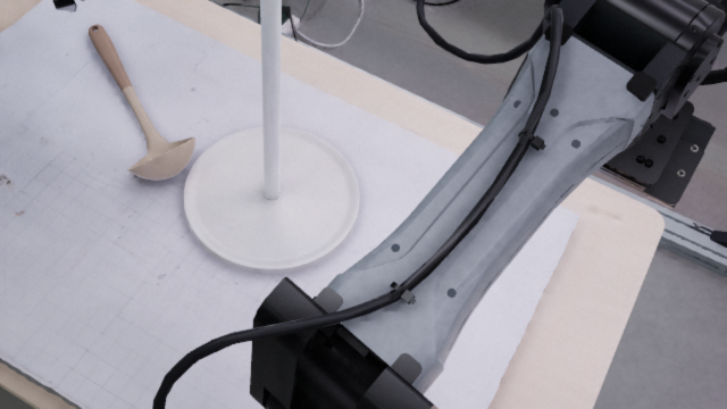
distant one of the surface at x=53, y=30, the white hook stand @ x=251, y=203 ... the surface at x=53, y=30
nearer the camera, the surface at x=126, y=127 or the surface at x=487, y=166 ... the surface at x=487, y=166
farthest of the ladle @ x=170, y=160 and the surface at x=491, y=232 ... the ladle @ x=170, y=160
the surface at x=462, y=9 distance from viewpoint ... 85 in
distance between the ladle @ x=170, y=160 and the white hook stand @ x=251, y=203 ... 4 in
